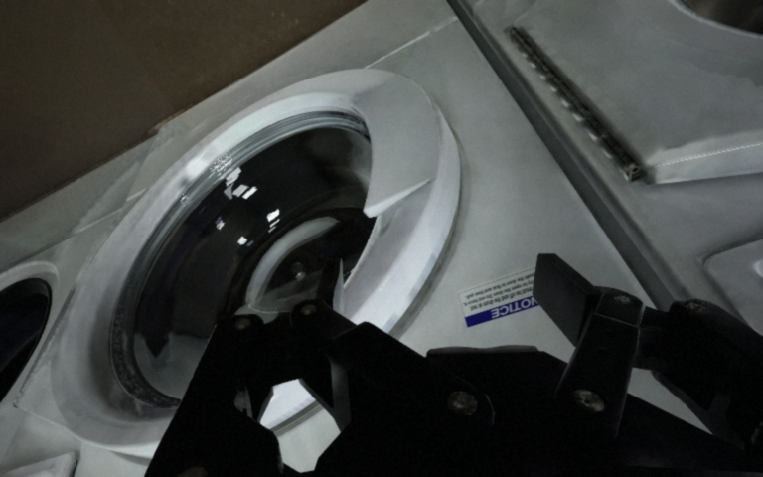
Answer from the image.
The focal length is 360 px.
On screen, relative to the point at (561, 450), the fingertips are higher.
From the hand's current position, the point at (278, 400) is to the left.
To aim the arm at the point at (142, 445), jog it 20.9 cm left and 18.1 cm down.
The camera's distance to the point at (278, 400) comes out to 26.5 cm.
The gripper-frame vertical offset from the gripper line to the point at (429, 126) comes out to 4.8 cm up.
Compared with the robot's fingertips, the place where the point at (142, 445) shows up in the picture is lower.
